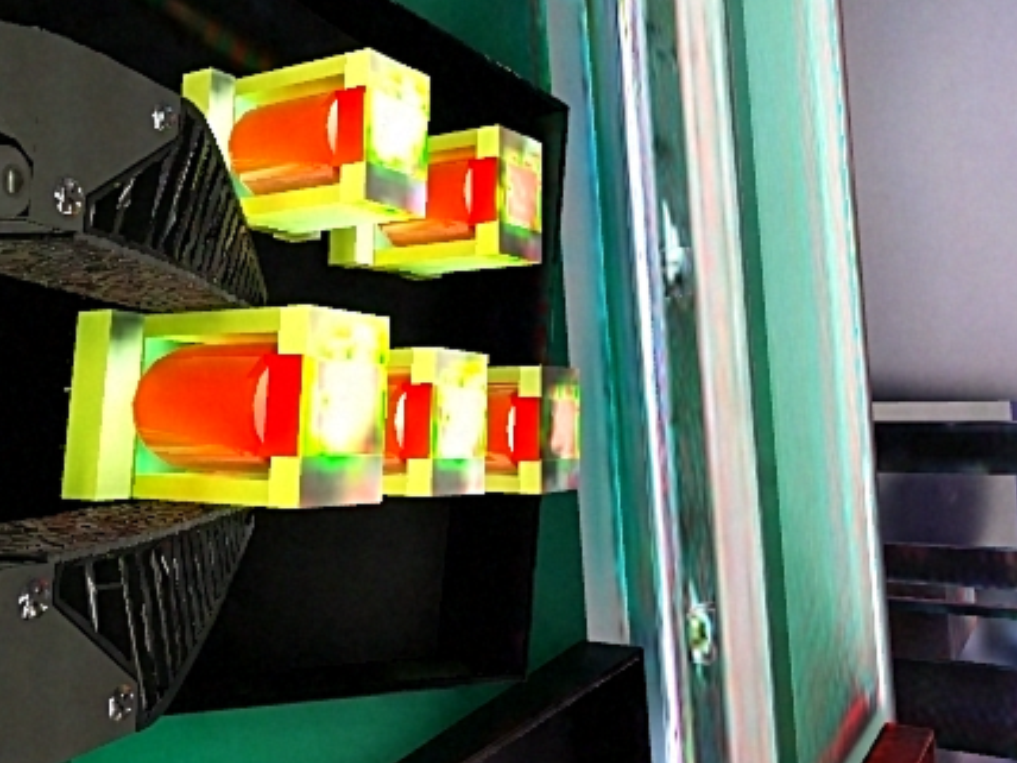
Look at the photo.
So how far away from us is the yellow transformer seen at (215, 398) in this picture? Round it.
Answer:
About 17 cm from the camera.
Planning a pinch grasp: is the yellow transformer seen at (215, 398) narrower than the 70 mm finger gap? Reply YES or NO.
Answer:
YES
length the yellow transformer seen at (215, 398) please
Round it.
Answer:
I make the yellow transformer seen at (215, 398) about 5 cm.
